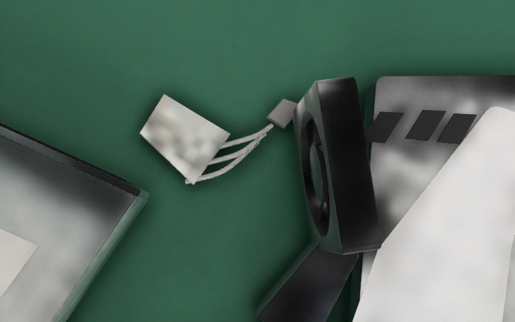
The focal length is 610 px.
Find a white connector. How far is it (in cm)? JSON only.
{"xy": [184, 129], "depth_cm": 26.3}
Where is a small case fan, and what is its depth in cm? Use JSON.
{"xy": [355, 216], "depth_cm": 20.7}
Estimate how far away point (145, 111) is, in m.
0.270
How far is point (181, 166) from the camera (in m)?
0.261
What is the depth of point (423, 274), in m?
0.253
